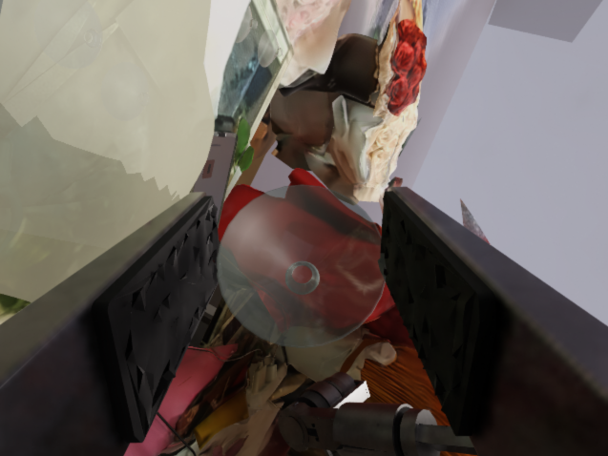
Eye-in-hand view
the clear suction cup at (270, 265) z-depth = 9.6cm
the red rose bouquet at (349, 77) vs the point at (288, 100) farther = the point at (288, 100)
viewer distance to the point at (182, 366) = 73.6cm
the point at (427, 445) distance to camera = 40.6cm
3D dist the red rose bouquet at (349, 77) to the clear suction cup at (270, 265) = 92.1cm
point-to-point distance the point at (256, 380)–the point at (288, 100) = 89.5cm
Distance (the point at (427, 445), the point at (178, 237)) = 45.2cm
